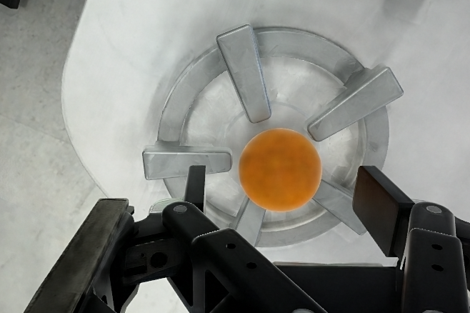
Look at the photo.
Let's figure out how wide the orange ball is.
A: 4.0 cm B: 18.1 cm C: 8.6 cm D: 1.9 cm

A

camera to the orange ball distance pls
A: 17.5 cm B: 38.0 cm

A

